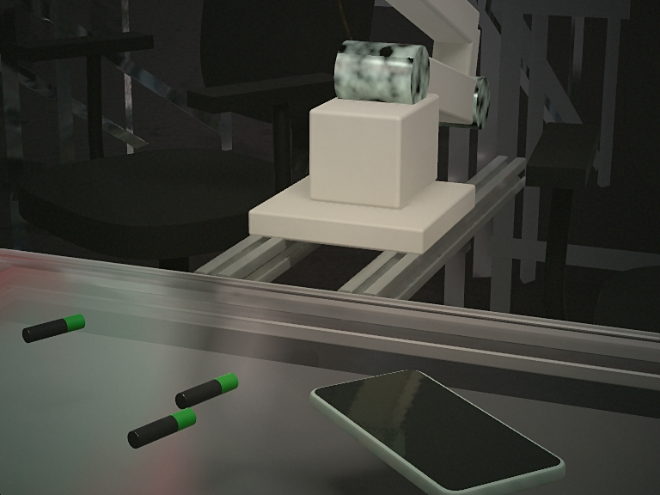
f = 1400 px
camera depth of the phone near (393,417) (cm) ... 77
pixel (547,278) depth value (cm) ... 183
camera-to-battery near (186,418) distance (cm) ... 77
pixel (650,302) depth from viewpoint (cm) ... 184
